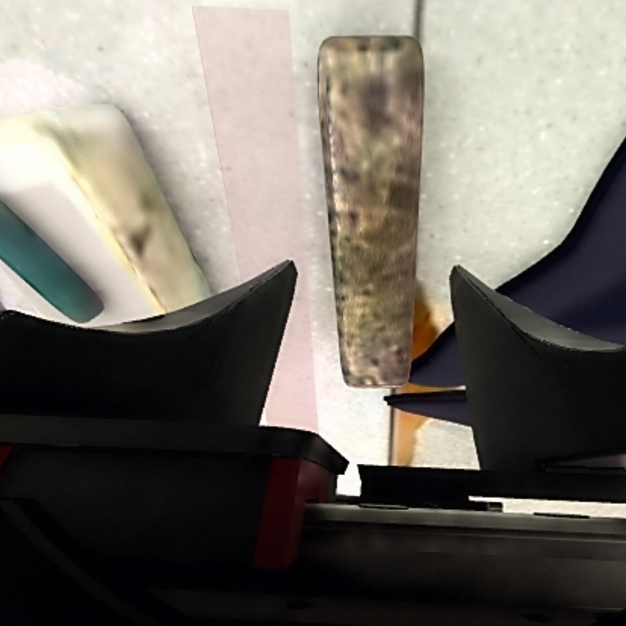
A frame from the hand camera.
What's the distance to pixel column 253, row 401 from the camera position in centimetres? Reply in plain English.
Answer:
The camera is 13.0 cm from pixel column 253, row 401.
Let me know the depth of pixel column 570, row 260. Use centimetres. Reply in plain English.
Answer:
It's 18.1 cm away.
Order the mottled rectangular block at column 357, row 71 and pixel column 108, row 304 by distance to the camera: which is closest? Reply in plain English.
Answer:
It looks like the mottled rectangular block at column 357, row 71 is nearer.
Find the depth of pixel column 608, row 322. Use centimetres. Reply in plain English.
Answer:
Maybe 20.3 cm.
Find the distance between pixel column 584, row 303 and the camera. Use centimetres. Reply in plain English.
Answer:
That's 19.7 cm.
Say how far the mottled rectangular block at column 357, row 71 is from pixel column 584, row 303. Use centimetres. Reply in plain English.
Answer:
Close to 21.5 cm.
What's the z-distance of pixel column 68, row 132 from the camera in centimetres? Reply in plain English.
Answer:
Maybe 17.3 cm.
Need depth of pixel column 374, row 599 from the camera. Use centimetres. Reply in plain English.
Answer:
Pixel column 374, row 599 sits about 3.5 cm away.
